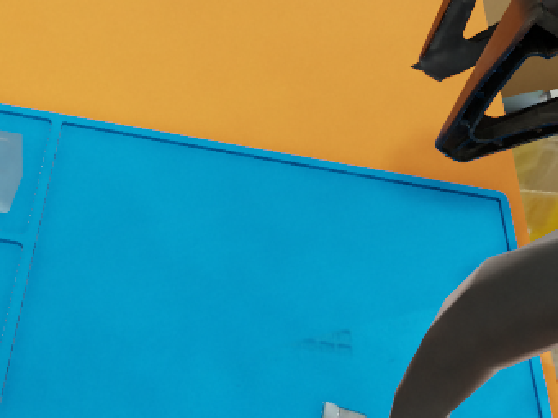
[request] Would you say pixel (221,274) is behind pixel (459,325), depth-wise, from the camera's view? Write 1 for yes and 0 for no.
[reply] 1
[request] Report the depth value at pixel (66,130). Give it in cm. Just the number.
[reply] 55.5
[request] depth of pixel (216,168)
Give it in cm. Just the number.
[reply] 55.9
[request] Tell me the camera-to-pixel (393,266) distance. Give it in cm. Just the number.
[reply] 53.9
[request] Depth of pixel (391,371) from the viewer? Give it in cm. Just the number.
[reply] 49.6
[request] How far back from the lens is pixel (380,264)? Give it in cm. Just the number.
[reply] 53.8
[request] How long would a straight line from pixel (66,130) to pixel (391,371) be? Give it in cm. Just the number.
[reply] 19.7
